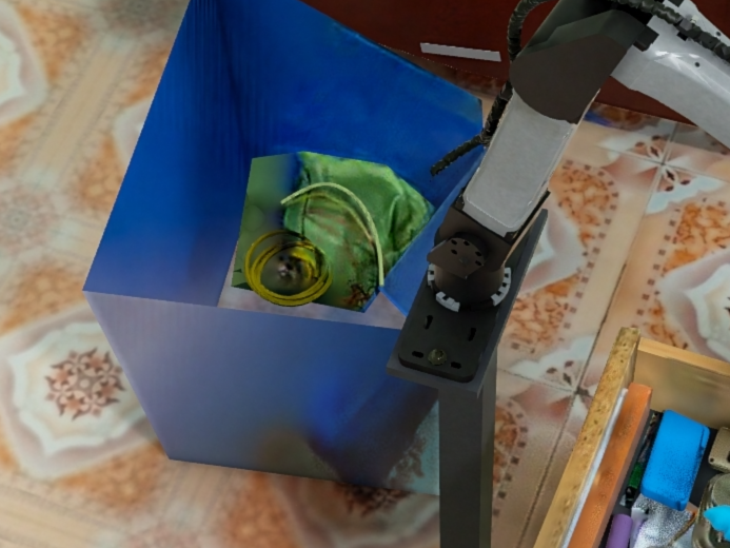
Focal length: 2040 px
I want to know how far the point at (405,190) is from the blue power bank at pixel (670,476). In feet, please. Roughly is fine. 2
I want to know how far the point at (279,121) is from the point at (511,135). In feet, please. Roughly is fine. 4
I want to know how far the point at (172,335) is from the purple cylinder at pixel (617,537). In feet, please. Roughly is fine. 2
I want to know how far the point at (350,461) is from the point at (300,321). In feet, please. Roughly is fine. 1
hey which is further back, the point at (511,135) or the blue power bank at pixel (670,476) blue power bank at pixel (670,476)
i need the depth for the point at (279,121)
In feet, please. Roughly is fine. 9
Hey, which is nearer the camera, the purple cylinder at pixel (617,537) or the point at (172,335)? purple cylinder at pixel (617,537)
Compare the depth of the point at (410,349) and the point at (350,461); which is closer to the camera? point at (410,349)
